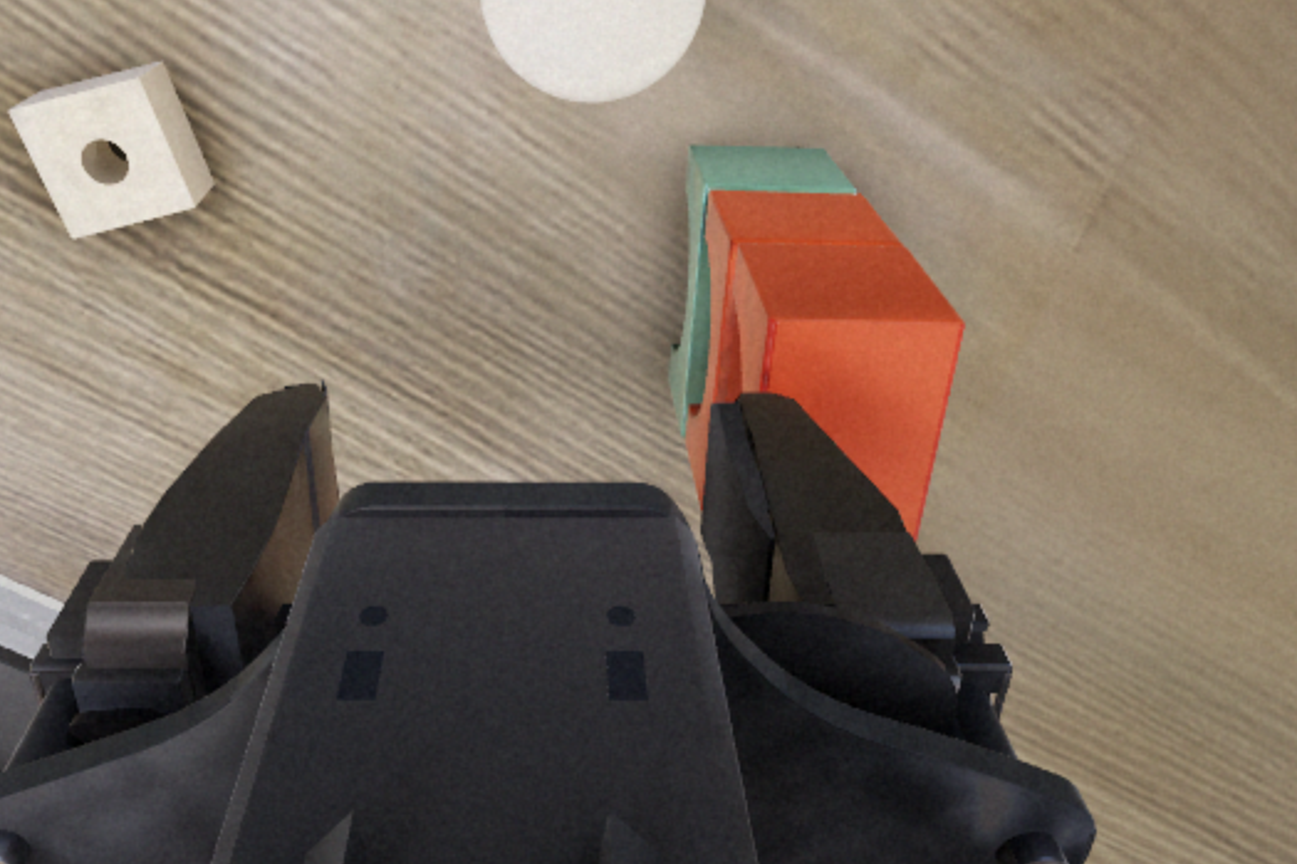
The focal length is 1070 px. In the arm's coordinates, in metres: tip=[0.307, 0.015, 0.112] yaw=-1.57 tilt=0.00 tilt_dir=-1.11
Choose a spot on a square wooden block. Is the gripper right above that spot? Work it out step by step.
Square wooden block: pixel (85, 112)
Spot straight below the gripper: (532, 199)
Error right in the picture ≈ -0.091 m
Error up in the picture ≈ 0.024 m
Picture right, in the arm's axes = (cos(yaw), sin(yaw)) = (cos(-1.57), sin(-1.57)) = (0.001, -1.000)
Picture up, in the arm's axes = (-sin(yaw), cos(yaw)) = (1.000, 0.001)
Move = error right · picture right + error up · picture up = -0.091 · (0.001, -1.000) + 0.024 · (1.000, 0.001) = (0.024, 0.091) m
New position = tip + move = (0.307, 0.015) + (0.024, 0.091) = (0.331, 0.106) m
Distance to move = √(0.024² + 0.091²) = 0.094 m
Lined up (within 0.02 m)? 0.094 ≥ 0.02, so no
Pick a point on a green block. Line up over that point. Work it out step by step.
Green block: pixel (694, 355)
Spot straight below the gripper: (532, 199)
Error right in the picture ≈ 0.035 m
Error up in the picture ≈ -0.025 m
Picture right, in the arm's axes = (cos(yaw), sin(yaw)) = (cos(-1.57), sin(-1.57)) = (0.001, -1.000)
Picture up, in the arm's axes = (-sin(yaw), cos(yaw)) = (1.000, 0.001)
Move = error right · picture right + error up · picture up = 0.035 · (0.001, -1.000) + (-0.025) · (1.000, 0.001) = (-0.025, -0.035) m
New position = tip + move = (0.307, 0.015) + (-0.025, -0.035) = (0.282, -0.020) m
Distance to move = √((-0.025)² + (-0.035)²) = 0.043 m
Lined up already (within 0.02 m)? 0.043 ≥ 0.02, so no
